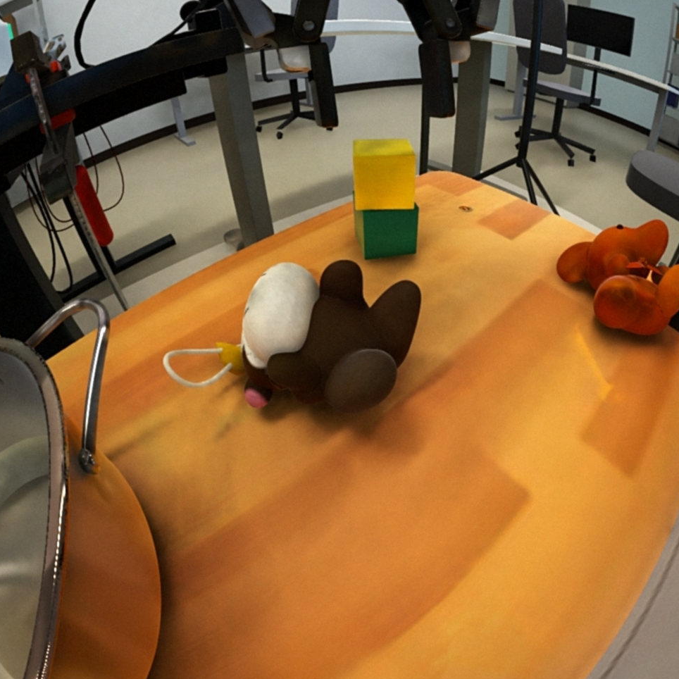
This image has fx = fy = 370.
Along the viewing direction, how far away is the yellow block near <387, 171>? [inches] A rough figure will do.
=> 6 inches.
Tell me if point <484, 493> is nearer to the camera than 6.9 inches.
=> Yes.
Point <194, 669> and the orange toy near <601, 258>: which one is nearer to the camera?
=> Point <194, 669>.
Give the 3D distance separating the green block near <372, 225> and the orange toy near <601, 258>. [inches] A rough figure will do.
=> 5 inches.
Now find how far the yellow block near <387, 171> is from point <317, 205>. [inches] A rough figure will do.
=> 56 inches.
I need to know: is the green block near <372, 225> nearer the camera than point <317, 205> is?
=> Yes.
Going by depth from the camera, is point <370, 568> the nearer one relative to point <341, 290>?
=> Yes.
